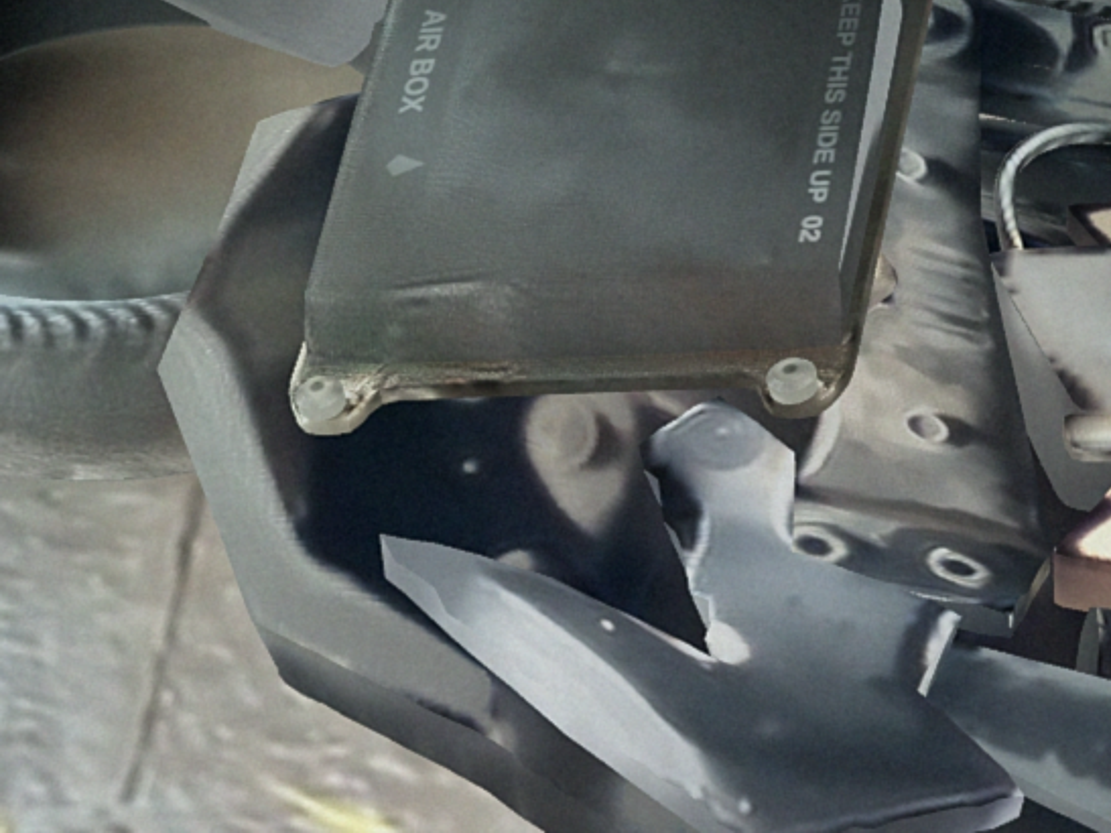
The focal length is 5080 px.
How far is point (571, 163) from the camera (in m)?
1.087
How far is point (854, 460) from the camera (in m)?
1.065
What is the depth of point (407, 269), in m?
1.076
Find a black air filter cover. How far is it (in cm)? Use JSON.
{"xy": [577, 120], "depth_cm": 109.6}
